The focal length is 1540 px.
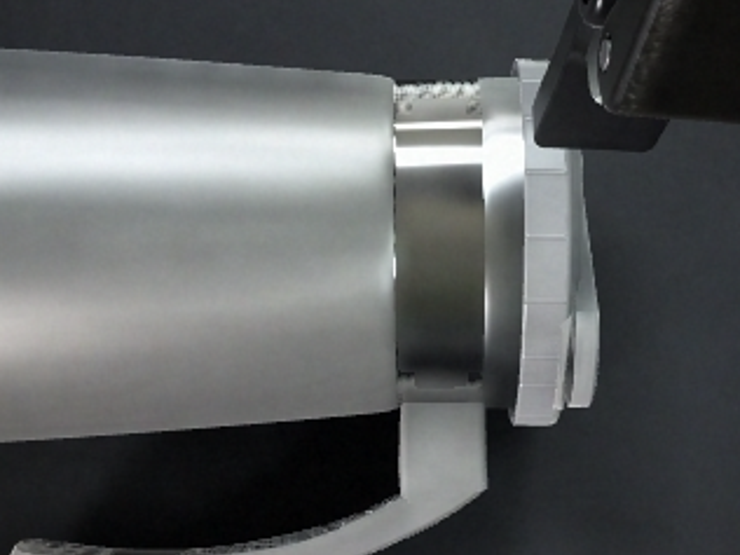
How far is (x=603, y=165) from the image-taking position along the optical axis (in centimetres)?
43.4

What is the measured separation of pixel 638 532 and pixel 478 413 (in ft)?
0.188

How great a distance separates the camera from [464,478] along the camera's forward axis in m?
0.361

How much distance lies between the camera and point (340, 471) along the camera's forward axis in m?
0.394

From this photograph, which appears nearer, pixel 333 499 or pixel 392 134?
pixel 392 134

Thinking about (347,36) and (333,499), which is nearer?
(333,499)

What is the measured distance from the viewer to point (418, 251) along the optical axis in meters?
0.334

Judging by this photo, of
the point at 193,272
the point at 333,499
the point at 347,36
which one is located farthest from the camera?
the point at 347,36

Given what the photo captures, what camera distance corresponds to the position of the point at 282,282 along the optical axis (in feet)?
1.094

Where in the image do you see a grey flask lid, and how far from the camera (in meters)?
[556,261], 0.329 meters

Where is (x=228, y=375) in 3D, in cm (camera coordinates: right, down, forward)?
(-3.1, 2.2, 34.3)

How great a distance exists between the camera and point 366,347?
13.41 inches

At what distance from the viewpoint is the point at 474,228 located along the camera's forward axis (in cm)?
33.4

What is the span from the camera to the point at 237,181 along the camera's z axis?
0.334m

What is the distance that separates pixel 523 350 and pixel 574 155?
45 millimetres

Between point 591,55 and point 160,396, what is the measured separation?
150 millimetres

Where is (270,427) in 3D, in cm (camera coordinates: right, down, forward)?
(-2.6, 3.9, 40.1)

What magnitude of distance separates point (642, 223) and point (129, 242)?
0.157m

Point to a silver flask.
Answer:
[310, 200]
